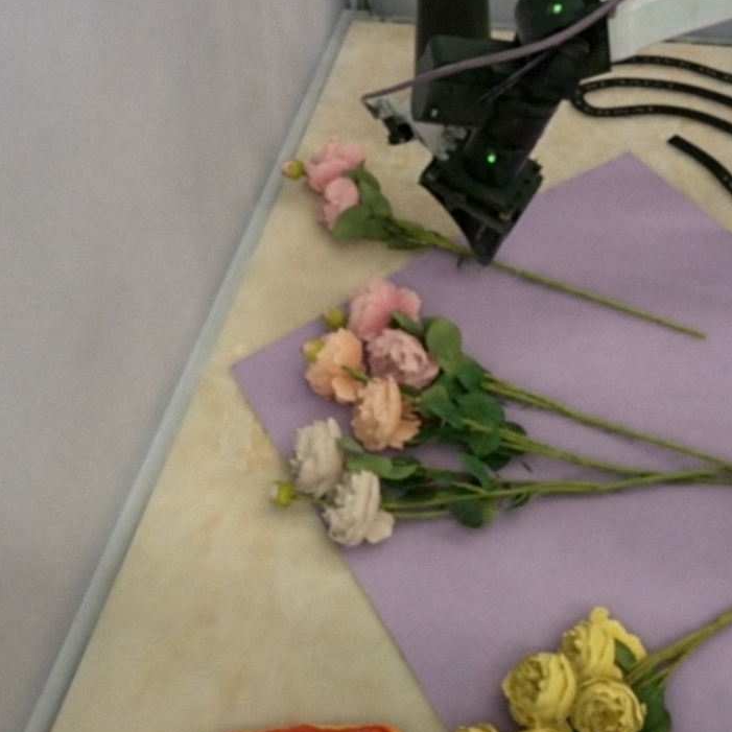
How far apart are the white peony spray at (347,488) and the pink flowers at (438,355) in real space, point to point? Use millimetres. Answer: Approx. 164 mm.
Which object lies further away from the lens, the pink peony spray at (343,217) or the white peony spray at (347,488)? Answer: The pink peony spray.
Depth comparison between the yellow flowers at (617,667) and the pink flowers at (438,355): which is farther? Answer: The pink flowers.
